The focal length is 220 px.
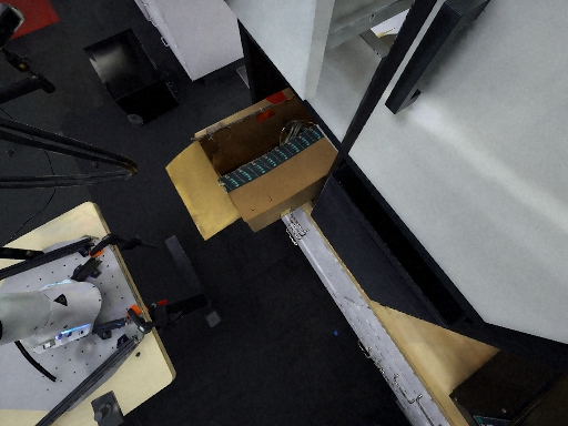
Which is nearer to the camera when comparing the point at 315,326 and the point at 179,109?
the point at 315,326

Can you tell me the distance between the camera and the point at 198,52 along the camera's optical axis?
1635 mm

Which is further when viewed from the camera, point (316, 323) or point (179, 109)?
point (179, 109)

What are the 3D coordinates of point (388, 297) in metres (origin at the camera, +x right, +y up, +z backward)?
(0.242, -0.196, -0.505)

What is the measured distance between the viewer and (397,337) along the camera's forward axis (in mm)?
676

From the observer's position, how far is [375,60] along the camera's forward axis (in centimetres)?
24.0

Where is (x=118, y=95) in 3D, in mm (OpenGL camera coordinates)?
(-1150, 811, -1517)

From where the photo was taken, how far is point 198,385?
136.8 centimetres

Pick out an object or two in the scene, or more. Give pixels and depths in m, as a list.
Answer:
- counter drawer (357, 295): 0.752 m

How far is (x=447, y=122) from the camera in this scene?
0.208m

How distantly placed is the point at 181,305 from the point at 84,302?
488 millimetres

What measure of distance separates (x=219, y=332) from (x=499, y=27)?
1.685 meters

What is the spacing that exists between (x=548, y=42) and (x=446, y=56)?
61 millimetres

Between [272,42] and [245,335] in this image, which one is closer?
[272,42]

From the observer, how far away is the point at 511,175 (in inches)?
7.35

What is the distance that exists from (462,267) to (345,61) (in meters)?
0.315

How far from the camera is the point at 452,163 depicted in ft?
0.746

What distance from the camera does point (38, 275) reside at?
73.2 centimetres
